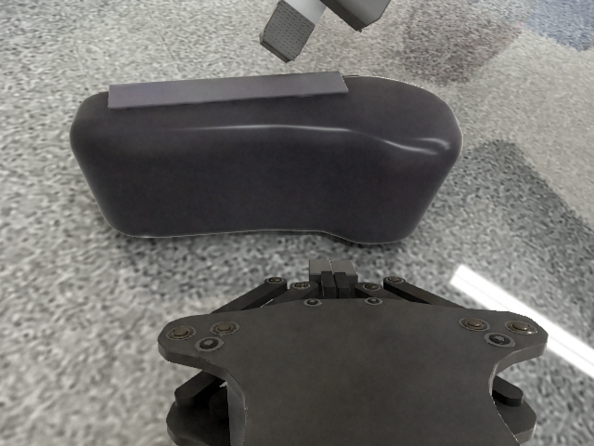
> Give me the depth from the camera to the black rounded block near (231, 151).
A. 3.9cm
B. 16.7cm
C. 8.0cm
B.
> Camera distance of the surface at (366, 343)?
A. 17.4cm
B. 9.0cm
B.
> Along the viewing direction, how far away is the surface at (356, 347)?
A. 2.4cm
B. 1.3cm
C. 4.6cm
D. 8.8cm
D.
